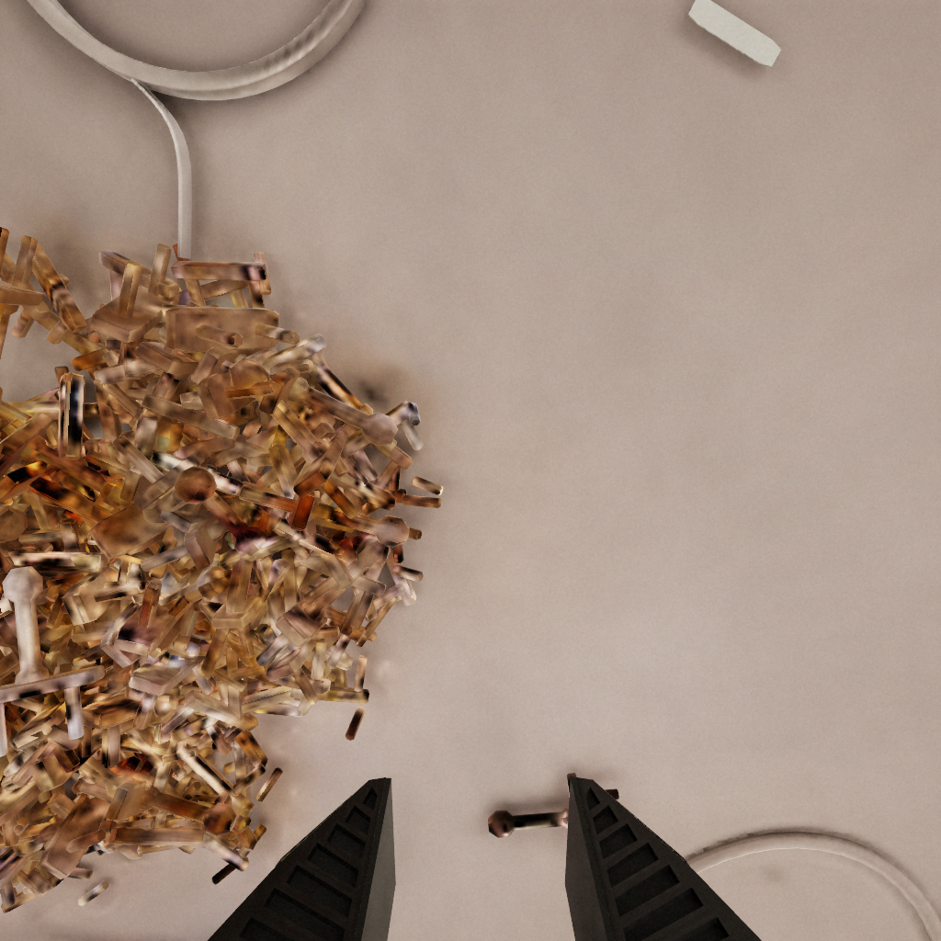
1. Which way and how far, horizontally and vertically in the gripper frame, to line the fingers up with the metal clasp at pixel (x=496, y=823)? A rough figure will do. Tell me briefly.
The gripper should go 1 cm right and 5 cm down.
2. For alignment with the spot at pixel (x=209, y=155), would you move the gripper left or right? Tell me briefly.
Looks like left.
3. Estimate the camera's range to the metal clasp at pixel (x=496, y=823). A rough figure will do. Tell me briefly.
Estimated at 18 cm.
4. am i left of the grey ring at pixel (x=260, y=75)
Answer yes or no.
no
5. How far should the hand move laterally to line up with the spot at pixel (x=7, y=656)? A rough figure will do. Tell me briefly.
Roughly 12 cm left.
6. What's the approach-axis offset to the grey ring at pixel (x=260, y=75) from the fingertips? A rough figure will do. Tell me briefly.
5 cm.
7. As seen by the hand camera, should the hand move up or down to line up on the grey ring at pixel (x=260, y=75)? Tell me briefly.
Up, in the image.
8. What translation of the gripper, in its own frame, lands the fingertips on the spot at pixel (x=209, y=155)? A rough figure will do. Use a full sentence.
It's 6 cm left, 14 cm up and 5 cm forward in the gripper's frame.
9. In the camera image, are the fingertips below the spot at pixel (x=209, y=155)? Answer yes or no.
Yes.
